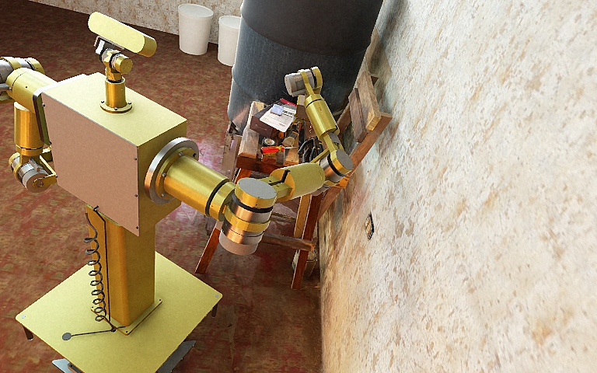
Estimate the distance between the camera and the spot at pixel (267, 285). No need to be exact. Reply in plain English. The depth is 2.1 m.
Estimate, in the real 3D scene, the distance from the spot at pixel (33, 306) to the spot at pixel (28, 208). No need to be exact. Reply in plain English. They're about 0.9 m apart.
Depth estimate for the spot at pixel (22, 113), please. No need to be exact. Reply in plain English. It's roughly 1.2 m from the lens.
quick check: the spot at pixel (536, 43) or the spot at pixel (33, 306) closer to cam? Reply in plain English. The spot at pixel (536, 43) is the nearer one.
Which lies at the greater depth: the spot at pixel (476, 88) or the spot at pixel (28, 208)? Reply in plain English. The spot at pixel (28, 208) is more distant.
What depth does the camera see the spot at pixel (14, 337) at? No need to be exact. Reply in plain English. That's 1.6 m.
